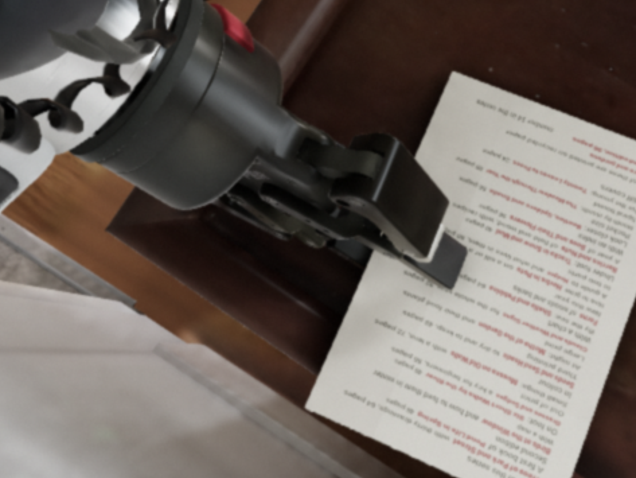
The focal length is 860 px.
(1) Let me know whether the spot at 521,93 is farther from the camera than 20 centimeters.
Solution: yes
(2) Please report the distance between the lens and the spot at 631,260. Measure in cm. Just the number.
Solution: 41.1
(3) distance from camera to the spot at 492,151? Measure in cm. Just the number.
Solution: 42.9
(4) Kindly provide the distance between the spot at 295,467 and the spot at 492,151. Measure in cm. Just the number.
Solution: 46.0
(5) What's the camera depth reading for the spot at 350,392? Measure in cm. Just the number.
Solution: 40.1
